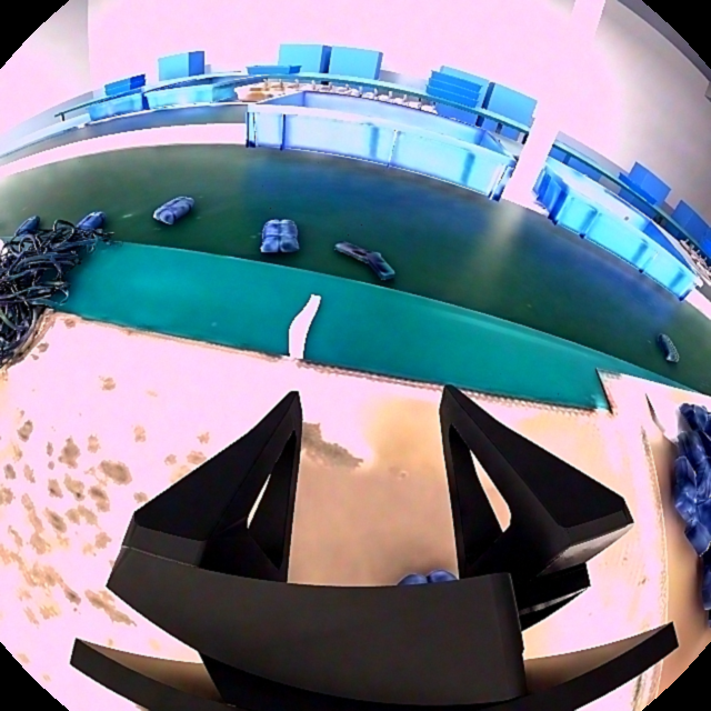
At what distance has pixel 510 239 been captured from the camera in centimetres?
39.9

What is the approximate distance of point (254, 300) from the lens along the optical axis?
230 millimetres

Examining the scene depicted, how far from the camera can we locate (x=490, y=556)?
2.52 inches

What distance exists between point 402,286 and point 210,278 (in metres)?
0.173

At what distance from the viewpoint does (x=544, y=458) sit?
0.060 meters

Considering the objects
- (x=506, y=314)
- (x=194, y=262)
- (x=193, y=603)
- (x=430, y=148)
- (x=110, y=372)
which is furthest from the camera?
(x=430, y=148)

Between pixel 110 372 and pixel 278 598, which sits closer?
pixel 278 598

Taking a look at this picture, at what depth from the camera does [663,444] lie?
0.201 meters

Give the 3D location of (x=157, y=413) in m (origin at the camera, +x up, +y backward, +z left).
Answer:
(-0.035, -0.161, 0.119)

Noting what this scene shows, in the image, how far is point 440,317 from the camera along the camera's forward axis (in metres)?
0.250

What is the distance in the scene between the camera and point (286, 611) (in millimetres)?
35

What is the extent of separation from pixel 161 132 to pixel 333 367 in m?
0.785

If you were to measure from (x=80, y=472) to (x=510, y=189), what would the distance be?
0.736m

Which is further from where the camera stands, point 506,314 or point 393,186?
point 393,186

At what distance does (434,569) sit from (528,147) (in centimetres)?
70.6

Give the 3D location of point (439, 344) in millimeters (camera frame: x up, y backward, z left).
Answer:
(8, -231, -63)

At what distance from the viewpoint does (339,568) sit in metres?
0.129
